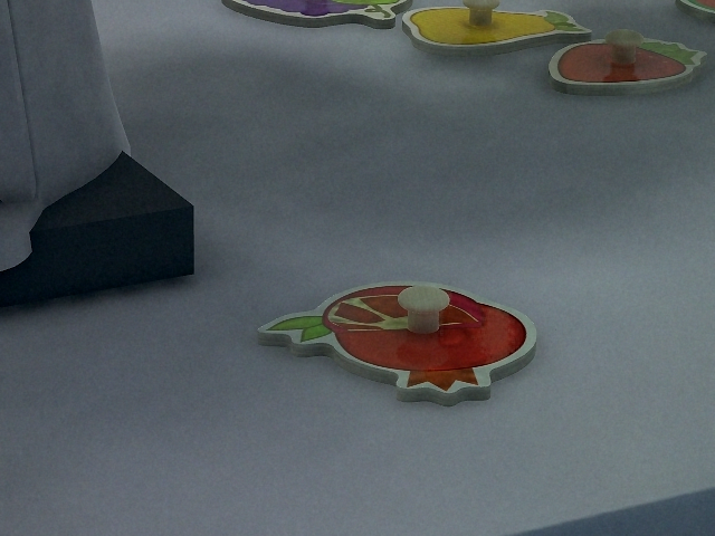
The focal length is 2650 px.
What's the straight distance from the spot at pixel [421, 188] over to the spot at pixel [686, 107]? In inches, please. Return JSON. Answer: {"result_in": 4.6}
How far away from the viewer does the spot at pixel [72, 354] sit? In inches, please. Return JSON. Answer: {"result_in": 25.9}
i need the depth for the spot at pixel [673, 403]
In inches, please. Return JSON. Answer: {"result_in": 25.1}
